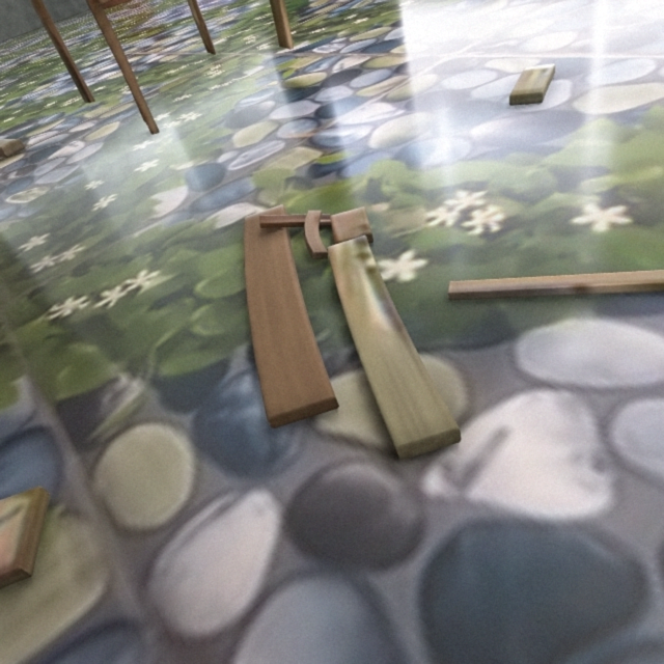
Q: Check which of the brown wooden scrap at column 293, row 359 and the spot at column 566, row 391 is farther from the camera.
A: the brown wooden scrap at column 293, row 359
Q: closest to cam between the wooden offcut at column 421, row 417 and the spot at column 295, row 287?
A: the wooden offcut at column 421, row 417
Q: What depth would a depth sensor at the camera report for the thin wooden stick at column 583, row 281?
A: 183 mm
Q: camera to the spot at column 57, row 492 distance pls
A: 178 mm
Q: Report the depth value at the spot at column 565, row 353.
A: 166 mm
